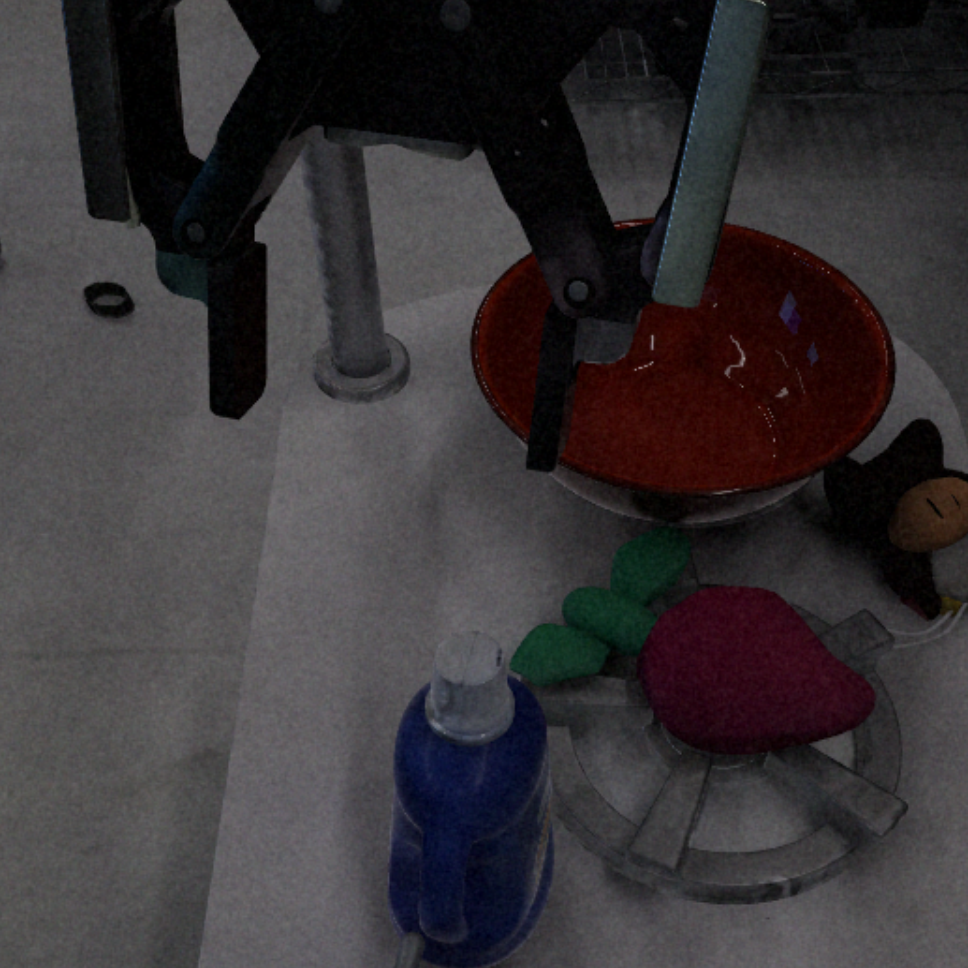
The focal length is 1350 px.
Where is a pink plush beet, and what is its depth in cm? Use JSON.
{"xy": [710, 645], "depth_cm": 44.2}
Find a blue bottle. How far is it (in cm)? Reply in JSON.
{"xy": [465, 839], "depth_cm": 37.3}
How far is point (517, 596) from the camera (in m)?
0.535
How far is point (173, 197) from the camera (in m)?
0.291
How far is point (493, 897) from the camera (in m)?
0.404
